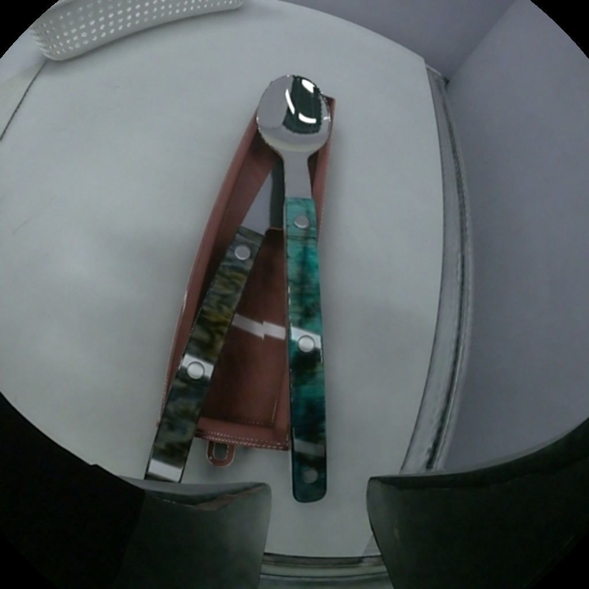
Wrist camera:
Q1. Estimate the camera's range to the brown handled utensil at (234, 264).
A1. 94 mm

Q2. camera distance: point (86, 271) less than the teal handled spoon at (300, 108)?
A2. yes

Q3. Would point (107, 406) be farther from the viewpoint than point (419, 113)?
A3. no

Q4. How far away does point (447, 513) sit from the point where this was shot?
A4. 27 mm

